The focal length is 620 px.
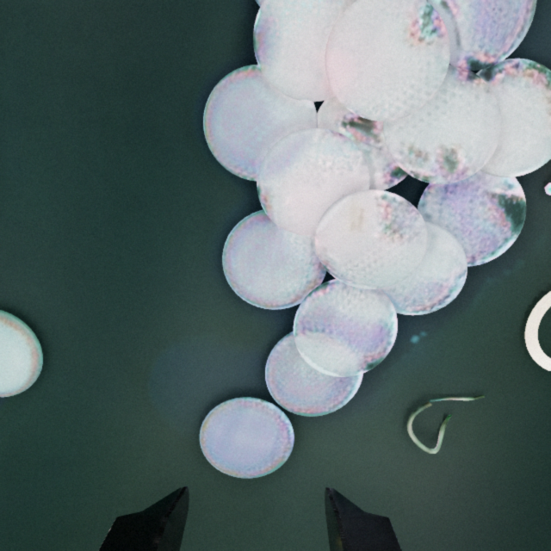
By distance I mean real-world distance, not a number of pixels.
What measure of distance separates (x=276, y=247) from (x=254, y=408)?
56 millimetres

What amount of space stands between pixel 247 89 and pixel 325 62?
0.022 meters

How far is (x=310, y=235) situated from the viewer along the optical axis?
183 mm

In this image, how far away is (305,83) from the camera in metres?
0.164

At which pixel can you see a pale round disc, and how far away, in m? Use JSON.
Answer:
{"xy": [234, 451], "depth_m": 0.208}

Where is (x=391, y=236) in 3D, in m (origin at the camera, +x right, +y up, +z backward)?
(0.032, 0.011, -0.174)

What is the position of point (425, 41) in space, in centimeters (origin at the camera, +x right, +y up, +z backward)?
(3.8, 5.9, -15.5)

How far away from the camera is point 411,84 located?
160 millimetres

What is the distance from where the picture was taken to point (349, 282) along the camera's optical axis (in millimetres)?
185

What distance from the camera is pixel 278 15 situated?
0.155 metres

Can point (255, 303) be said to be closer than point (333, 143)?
No

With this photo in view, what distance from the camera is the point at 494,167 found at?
174 millimetres

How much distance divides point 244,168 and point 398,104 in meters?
0.045

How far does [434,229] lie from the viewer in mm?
179

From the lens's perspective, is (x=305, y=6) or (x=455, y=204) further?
(x=455, y=204)

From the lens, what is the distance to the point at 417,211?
17.2 cm

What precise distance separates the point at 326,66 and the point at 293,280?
0.203 ft
